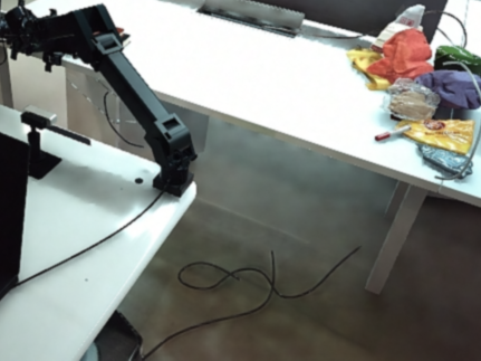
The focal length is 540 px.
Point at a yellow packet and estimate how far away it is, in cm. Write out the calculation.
Location: (434, 134)
Opposite edges: (408, 137), (472, 137)
Span in pixels = 472 - 408 = 64 px
Physical span ≈ 16.7 cm
Depth = focal length * physical span / span in pixels = 540 * 16.7 / 64 = 140.9 cm
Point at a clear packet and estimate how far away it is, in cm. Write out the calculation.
Location: (400, 98)
Opposite edges: (388, 90), (434, 113)
Span in pixels = sqrt((434 - 388)^2 + (113 - 90)^2) = 51 px
Physical span ≈ 14.0 cm
Depth = focal length * physical span / span in pixels = 540 * 14.0 / 51 = 148.2 cm
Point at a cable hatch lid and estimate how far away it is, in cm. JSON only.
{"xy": [288, 16], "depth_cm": 190.2}
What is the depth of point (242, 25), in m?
1.890
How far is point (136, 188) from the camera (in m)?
1.159
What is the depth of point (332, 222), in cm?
220.4
